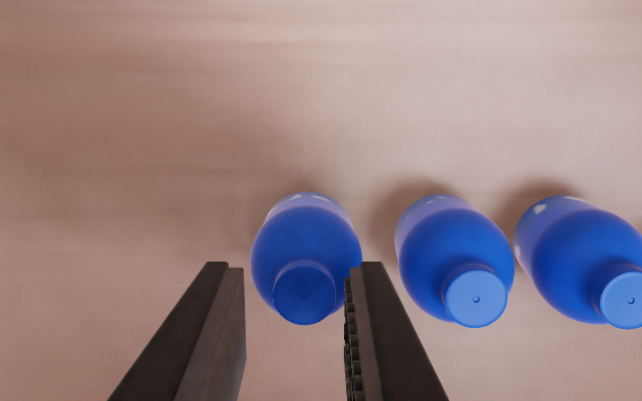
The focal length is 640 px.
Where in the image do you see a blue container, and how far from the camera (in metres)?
[554, 232], 0.144 metres

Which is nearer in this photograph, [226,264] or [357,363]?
[357,363]

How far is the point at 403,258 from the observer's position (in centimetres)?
14.4

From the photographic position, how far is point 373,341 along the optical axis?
9.3cm

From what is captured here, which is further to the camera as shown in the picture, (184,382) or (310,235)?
(310,235)

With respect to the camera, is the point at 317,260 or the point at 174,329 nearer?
the point at 174,329

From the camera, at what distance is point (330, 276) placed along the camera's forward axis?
0.423 ft

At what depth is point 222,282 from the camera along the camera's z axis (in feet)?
0.38

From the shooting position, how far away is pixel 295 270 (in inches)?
4.95

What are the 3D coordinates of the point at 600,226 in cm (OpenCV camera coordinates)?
(6.0, 0.5, 13.8)

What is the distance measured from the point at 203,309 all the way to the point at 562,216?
0.286ft

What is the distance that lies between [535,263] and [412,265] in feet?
0.10

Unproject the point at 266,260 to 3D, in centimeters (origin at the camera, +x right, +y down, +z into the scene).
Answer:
(-1.2, 1.3, 13.5)

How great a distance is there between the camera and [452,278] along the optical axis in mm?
127

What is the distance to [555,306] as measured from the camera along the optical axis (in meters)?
0.14

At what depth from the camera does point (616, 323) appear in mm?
129

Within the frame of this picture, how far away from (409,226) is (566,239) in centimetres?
3.4

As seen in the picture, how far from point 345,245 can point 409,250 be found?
1.5 cm
